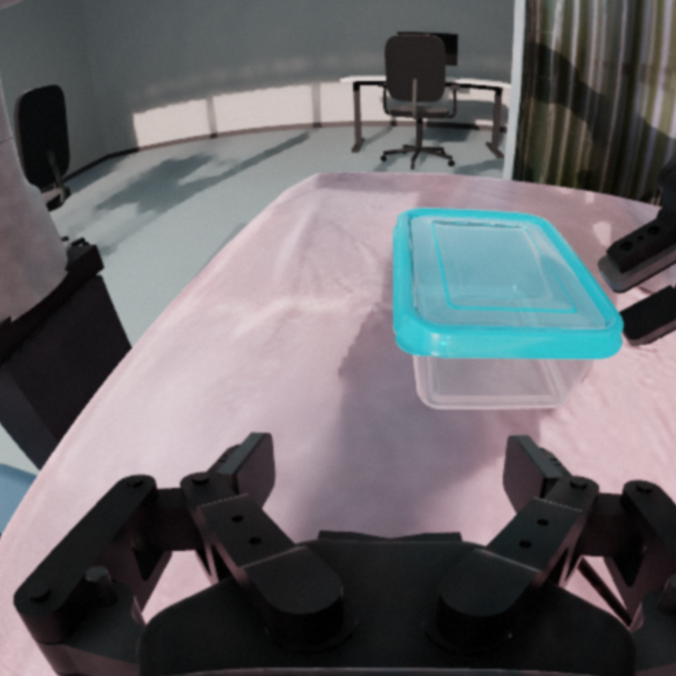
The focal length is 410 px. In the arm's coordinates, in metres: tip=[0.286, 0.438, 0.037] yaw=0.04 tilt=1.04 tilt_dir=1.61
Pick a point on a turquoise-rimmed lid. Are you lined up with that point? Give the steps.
Turquoise-rimmed lid: at (473, 298)
Spot straight below the gripper: (388, 494)
Offset right in the picture ≈ 0.037 m
Offset up in the picture ≈ 0.064 m
Picture right, in the arm's axes = (cos(yaw), sin(yaw)) = (cos(0.04), sin(0.04)) = (0.999, 0.040)
Picture up, in the arm's axes = (-sin(yaw), cos(yaw)) = (-0.040, 0.999)
Move = offset right × picture right + offset up × picture up = 0.037 × (0.999, 0.040) + 0.064 × (-0.040, 0.999) = (0.034, 0.065) m
New position = tip + move = (0.286, 0.438) + (0.034, 0.065) = (0.320, 0.503) m
Distance to move = √(0.034² + 0.065²) = 0.073 m
Lined up (within 0.02 m)? 0.073 ≥ 0.02, so no
